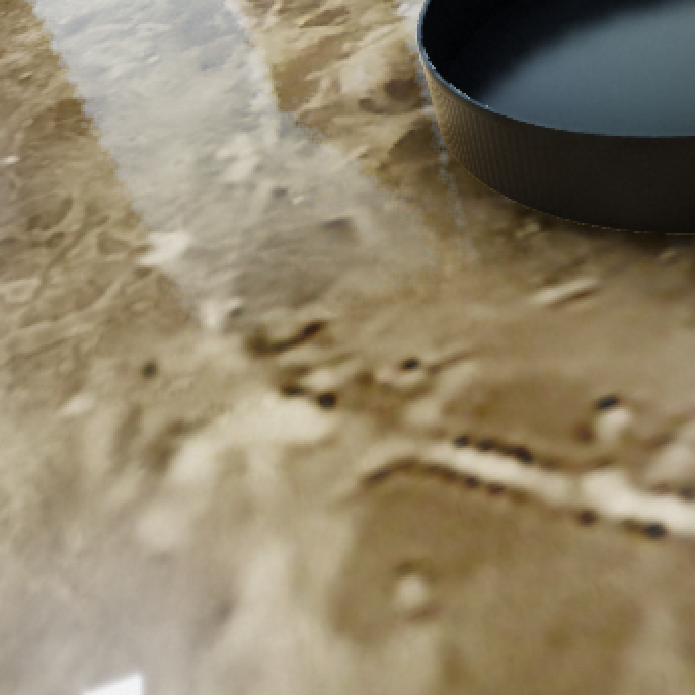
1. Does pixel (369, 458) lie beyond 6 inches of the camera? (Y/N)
N
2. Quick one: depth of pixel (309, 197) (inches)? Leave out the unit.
6.1
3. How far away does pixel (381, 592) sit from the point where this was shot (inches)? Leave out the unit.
4.0
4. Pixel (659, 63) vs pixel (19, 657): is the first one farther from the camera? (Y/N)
Y
